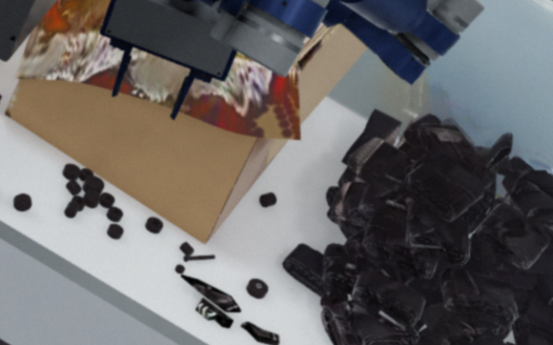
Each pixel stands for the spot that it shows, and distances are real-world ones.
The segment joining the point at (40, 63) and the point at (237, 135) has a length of 0.27 meters.
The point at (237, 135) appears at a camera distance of 3.69 meters.
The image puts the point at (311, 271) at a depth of 3.79 meters.
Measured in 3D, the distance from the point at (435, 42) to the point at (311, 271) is 0.54 meters.
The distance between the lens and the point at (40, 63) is 3.74 meters.
